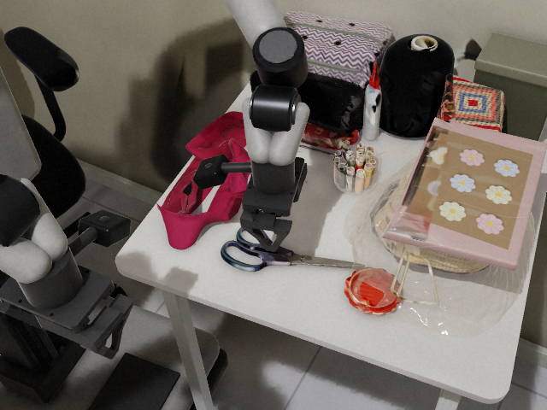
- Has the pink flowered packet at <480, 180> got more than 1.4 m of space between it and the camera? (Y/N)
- N
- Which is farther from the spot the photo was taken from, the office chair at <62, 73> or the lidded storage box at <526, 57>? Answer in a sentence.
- Measured from the camera, the farther of the office chair at <62, 73> and the lidded storage box at <526, 57> is the office chair.
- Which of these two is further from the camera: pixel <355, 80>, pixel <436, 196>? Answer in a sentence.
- In this photo, of pixel <355, 80> and pixel <436, 196>, the more distant one is pixel <355, 80>.
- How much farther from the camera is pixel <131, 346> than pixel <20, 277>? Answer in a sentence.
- The front-to-back separation from pixel <20, 277> back to pixel <131, 346> is 0.901 m.
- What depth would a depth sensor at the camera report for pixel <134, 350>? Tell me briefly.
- Pixel <134, 350> appears at a camera distance of 1.464 m.
